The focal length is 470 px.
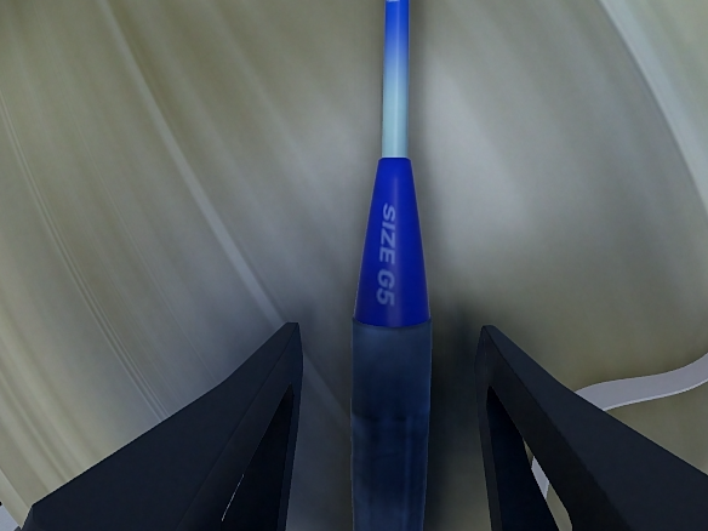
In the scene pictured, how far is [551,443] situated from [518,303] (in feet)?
0.268

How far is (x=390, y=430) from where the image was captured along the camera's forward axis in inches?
4.96

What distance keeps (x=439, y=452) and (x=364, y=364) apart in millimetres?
52

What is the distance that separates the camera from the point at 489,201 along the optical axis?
0.444 ft

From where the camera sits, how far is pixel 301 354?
11.3 centimetres

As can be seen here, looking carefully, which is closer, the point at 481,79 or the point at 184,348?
the point at 481,79

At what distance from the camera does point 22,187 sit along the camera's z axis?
0.145 meters

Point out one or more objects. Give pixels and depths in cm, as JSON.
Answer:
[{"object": "blue badminton racket", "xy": [387, 370], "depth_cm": 12.3}, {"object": "long white strip", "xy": [604, 400], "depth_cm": 13.1}]

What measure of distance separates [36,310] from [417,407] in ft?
0.473

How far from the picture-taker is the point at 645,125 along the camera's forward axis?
12.7 centimetres

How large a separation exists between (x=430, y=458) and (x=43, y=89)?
0.632 ft

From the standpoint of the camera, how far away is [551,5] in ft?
0.405

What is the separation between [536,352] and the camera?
142 mm

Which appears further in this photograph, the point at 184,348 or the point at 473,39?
the point at 184,348

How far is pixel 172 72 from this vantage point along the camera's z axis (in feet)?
0.443

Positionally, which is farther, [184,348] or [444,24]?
[184,348]

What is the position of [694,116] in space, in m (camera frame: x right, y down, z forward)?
(0.116, -0.051, 0.125)

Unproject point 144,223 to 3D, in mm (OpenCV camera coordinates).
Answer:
(-69, -13, 144)
